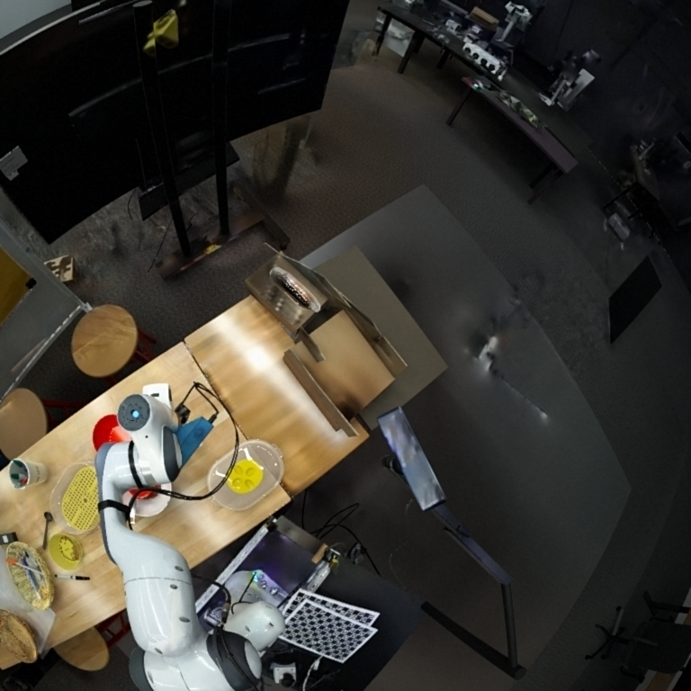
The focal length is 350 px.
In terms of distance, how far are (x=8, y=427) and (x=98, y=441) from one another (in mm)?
778

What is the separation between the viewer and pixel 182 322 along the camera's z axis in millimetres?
1932

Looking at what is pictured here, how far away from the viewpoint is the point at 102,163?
1055 millimetres

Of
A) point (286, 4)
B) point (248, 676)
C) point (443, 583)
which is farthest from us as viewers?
point (443, 583)

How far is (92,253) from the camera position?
189.2 centimetres

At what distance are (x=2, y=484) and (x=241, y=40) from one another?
1.885m

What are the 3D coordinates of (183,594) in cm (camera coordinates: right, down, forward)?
(-22.9, 35.2, 36.8)

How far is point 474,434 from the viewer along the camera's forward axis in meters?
2.176

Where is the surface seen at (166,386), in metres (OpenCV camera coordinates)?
(-0.398, 0.091, 0.700)

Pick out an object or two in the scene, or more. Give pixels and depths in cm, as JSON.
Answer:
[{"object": "wicker basket", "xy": [49, 588], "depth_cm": 59.8}, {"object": "white cup", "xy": [33, 471], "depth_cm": 67.7}, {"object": "clear plastic container", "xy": [287, 289], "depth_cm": 98.7}, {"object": "yellow bowl", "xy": [54, 542], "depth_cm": 68.4}, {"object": "cardboard box", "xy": [335, 370], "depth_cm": 103.2}]

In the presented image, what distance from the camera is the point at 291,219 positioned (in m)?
2.320

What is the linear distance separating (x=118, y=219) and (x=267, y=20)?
5.657 feet

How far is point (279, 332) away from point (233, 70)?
1154mm

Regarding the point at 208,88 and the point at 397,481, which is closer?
the point at 208,88

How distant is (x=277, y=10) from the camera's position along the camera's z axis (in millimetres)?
938

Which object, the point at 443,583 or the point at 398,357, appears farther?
the point at 443,583

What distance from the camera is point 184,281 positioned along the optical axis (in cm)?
200.8

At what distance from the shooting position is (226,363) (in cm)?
102.1
